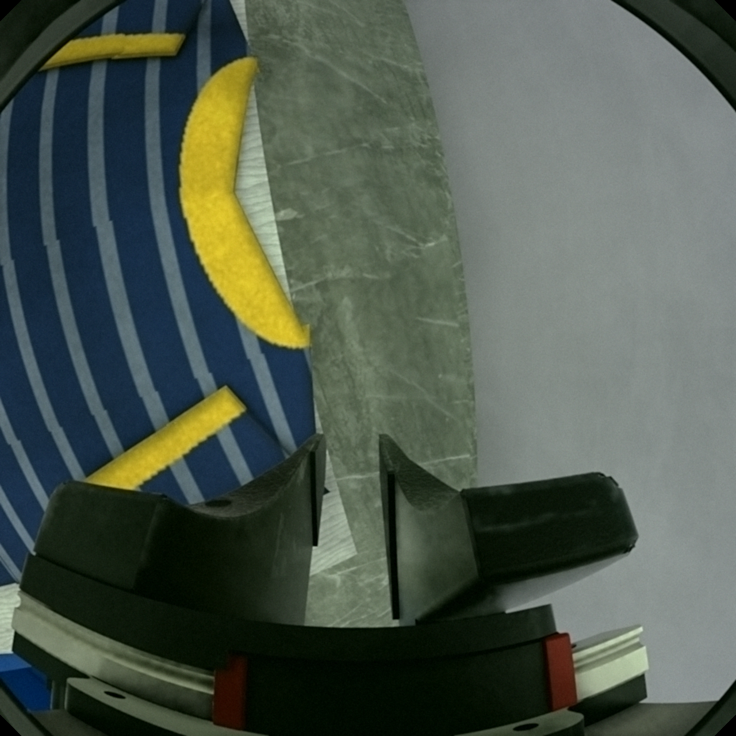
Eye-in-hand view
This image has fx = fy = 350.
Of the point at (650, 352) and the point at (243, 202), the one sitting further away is the point at (650, 352).
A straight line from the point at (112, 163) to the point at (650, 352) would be 328 mm long.
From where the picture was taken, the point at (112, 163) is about 105 mm away.
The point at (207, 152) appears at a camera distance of 124 mm.
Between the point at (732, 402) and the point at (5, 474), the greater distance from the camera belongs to the point at (732, 402).
